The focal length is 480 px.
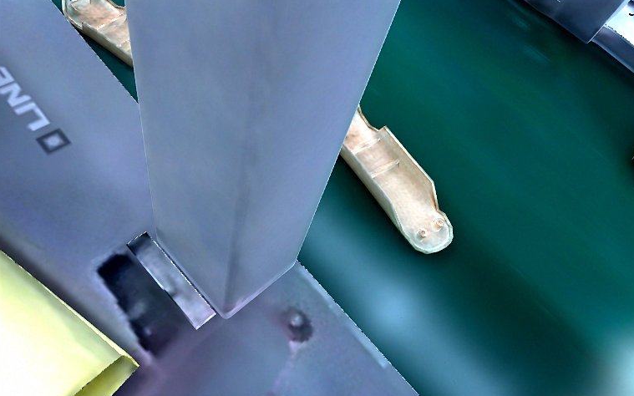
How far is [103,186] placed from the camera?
203 mm

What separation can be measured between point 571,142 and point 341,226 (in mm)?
170

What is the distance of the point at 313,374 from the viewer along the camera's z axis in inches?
7.15

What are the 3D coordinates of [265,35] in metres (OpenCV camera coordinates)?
(-0.008, -0.025, 0.074)

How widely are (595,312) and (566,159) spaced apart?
9.8 centimetres

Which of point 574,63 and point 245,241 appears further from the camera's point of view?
point 574,63

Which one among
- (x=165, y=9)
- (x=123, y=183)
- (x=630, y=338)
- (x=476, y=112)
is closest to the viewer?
(x=165, y=9)

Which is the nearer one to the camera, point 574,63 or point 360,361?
point 360,361

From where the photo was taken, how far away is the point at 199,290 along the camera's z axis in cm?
18.8

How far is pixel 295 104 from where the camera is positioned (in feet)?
0.32

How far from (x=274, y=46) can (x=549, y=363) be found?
0.21 metres

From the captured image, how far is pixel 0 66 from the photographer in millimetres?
223

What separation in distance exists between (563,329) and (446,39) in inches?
7.85

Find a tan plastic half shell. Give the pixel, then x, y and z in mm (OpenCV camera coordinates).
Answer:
(398, 185), at (42, -6, 252)

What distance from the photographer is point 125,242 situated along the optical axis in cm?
19.2

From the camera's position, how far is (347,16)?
86mm

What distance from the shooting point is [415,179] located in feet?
0.82

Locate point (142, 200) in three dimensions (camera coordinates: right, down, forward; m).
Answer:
(-0.073, 0.001, 0.203)
